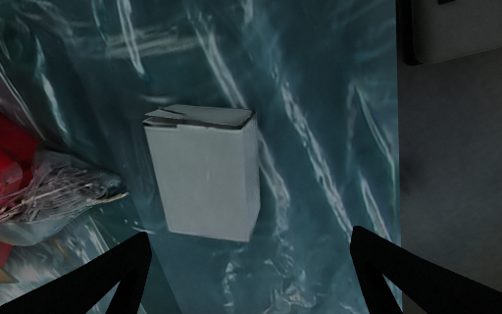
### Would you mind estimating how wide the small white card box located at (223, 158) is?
about 94 mm

